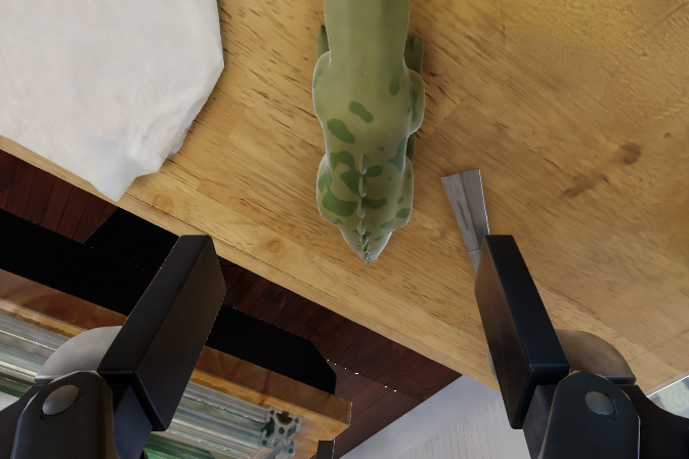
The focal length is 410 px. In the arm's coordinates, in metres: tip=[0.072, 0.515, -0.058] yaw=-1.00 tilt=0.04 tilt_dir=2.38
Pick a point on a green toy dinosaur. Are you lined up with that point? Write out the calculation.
Green toy dinosaur: pixel (359, 122)
Spot straight below the gripper: (361, 171)
Offset right in the image ≈ 0.000 m
Offset up in the image ≈ 0.018 m
Image right, in the arm's axes = (cos(yaw), sin(yaw)) = (cos(-1.00), sin(-1.00)) = (0.540, -0.841)
Image up, in the arm's axes = (-sin(yaw), cos(yaw)) = (0.841, 0.540)
Move = offset right × image right + offset up × image up = 0.000 × (0.540, -0.841) + 0.018 × (0.841, 0.540) = (0.015, 0.010) m
Target = tip + move = (0.072, 0.515) + (0.015, 0.010) = (0.087, 0.525) m
Distance to move = √(0.015² + 0.010²) = 0.018 m
Lined up (within 0.02 m)? 0.018 < 0.02, so yes
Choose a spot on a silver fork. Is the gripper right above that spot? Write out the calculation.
Silver fork: pixel (472, 197)
Spot straight below the gripper: (361, 171)
Offset right in the image ≈ 0.056 m
Offset up in the image ≈ -0.050 m
Image right, in the arm's axes = (cos(yaw), sin(yaw)) = (cos(-1.00), sin(-1.00)) = (0.540, -0.841)
Image up, in the arm's axes = (-sin(yaw), cos(yaw)) = (0.841, 0.540)
Move = offset right × image right + offset up × image up = 0.056 × (0.540, -0.841) + (-0.050) × (0.841, 0.540) = (-0.012, -0.074) m
Target = tip + move = (0.072, 0.515) + (-0.012, -0.074) = (0.060, 0.441) m
Distance to move = √((-0.012)² + (-0.074)²) = 0.075 m
Lined up (within 0.02 m)? 0.075 ≥ 0.02, so no
